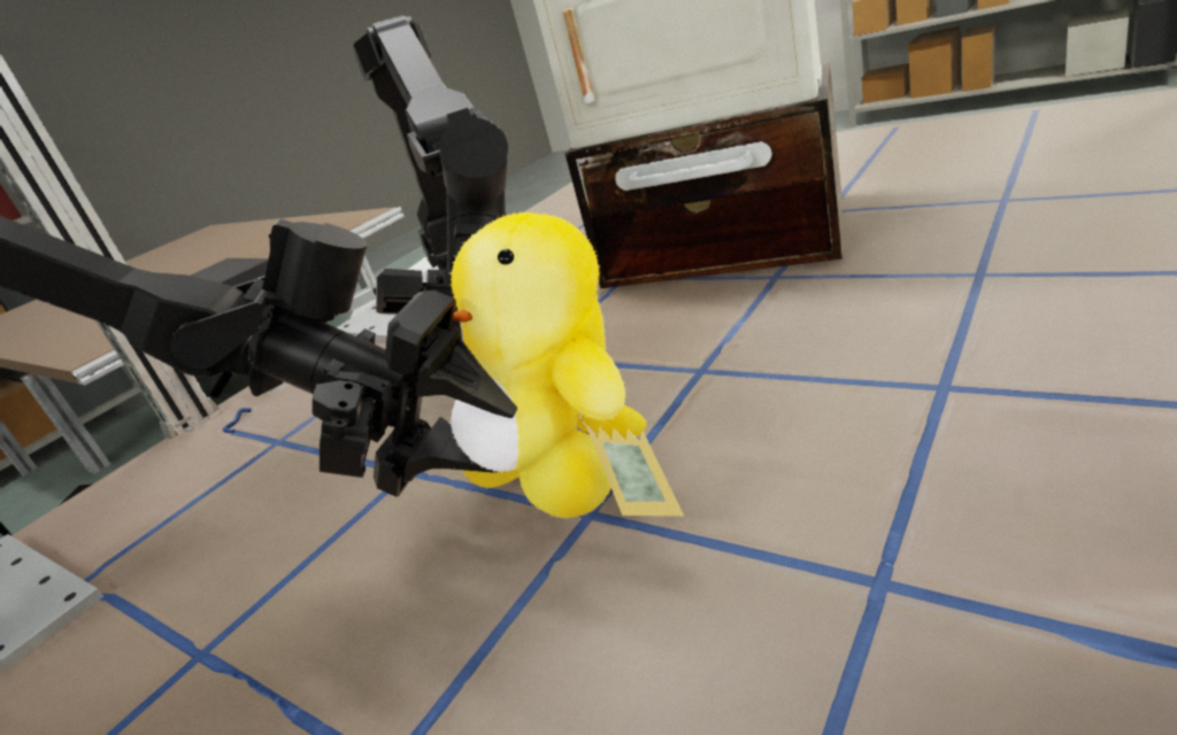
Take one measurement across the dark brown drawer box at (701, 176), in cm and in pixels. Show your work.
Real size ≈ 35.3 cm
Edges: (575, 192), (838, 160)
Size in the image = √((838 - 575)² + (192 - 160)²) = 265 px
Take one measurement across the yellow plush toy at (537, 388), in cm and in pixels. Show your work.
Real size ≈ 23.4 cm
Edges: (483, 227), (580, 515)
Size in the image = √((580 - 483)² + (515 - 227)²) = 304 px
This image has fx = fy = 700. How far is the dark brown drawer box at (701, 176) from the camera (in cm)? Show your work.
Depth = focal length × real size / size in the image = 700 × 35.3 / 265 = 93.2 cm
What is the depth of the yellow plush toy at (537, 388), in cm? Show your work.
Depth = focal length × real size / size in the image = 700 × 23.4 / 304 = 53.9 cm
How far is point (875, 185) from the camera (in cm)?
115.3
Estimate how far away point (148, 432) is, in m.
1.830
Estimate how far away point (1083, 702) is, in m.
0.372
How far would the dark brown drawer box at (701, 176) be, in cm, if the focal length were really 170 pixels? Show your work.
Depth = focal length × real size / size in the image = 170 × 35.3 / 265 = 22.6 cm
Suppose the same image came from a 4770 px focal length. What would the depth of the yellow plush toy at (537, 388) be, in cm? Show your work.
Depth = focal length × real size / size in the image = 4770 × 23.4 / 304 = 367.2 cm
